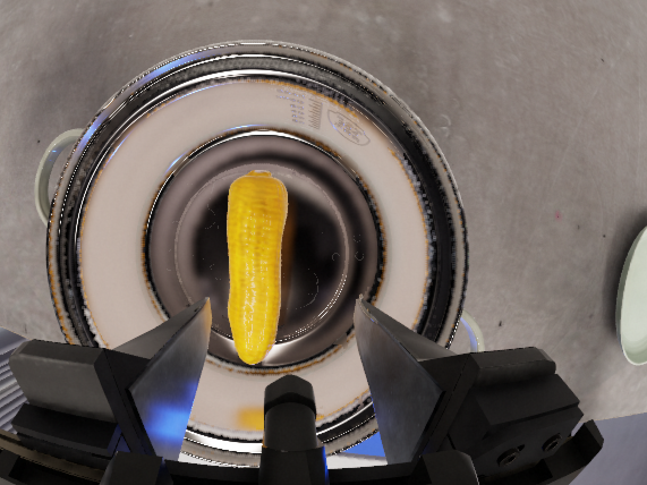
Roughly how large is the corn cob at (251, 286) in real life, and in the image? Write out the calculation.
True size ≈ 12.7 cm
Edges: (246, 362), (260, 170)
Size in pixels = √((260 − 246)² + (362 − 170)²) = 193 px
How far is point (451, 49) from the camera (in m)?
0.240
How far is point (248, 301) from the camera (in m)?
0.204
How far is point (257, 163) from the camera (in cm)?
23.0
